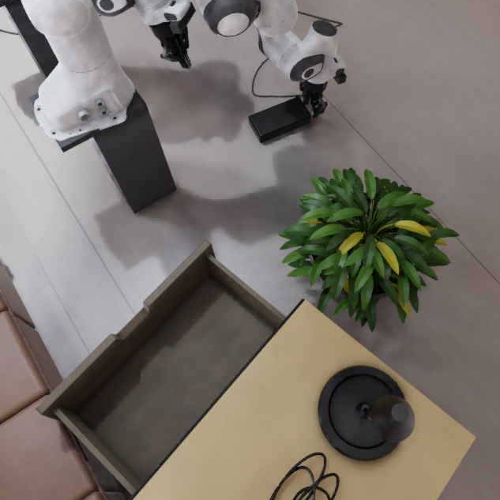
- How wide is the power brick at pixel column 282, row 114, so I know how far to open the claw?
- 0.3 feet.
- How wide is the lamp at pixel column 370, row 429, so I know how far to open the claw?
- 0.5 feet.
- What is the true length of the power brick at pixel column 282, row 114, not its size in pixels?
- 0.6 feet.
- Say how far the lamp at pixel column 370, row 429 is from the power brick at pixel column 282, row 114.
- 3.4 feet.
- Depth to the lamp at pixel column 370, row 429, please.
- 3.2 feet.
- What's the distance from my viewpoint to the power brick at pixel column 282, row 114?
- 5.7 feet.
